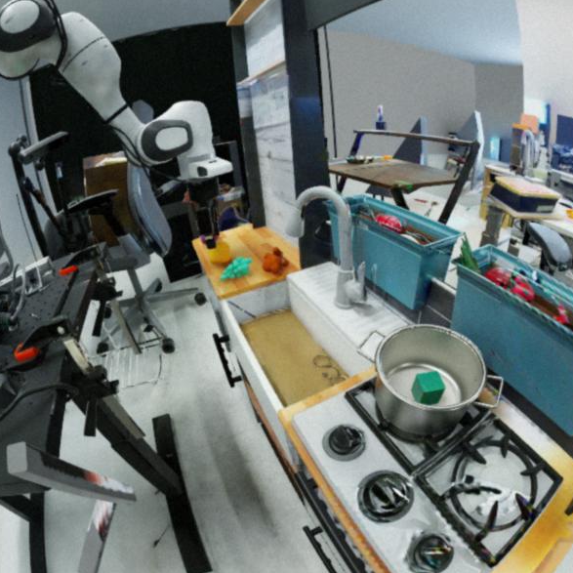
Am I right that the point at (55, 244) is closer to the camera than the steel pot seen at (411, 416), or not?
A) Yes
B) No
Answer: B
What's the distance from my viewpoint to the point at (277, 343)?
A) 87.2 centimetres
B) 61.4 centimetres
C) 176.1 centimetres
D) 123.9 centimetres
Answer: B
Which of the green block seen at (433, 390) and the stove knob seen at (432, 557) is at the front, depth-wise?
A) the stove knob
B) the green block
Answer: A
What's nearer the camera in this picture, the point at (431, 564) or the point at (284, 245)?
A) the point at (284, 245)
B) the point at (431, 564)
Answer: B
Estimate depth: the point at (272, 376).
A) 75.6 centimetres
B) 107.2 centimetres
C) 53.4 centimetres
D) 37.6 centimetres
Answer: C
When you look at this picture and think about how far things are from the camera, which would you say is nearer, the point at (23, 482) or the point at (135, 215)?
A) the point at (23, 482)
B) the point at (135, 215)
Answer: A
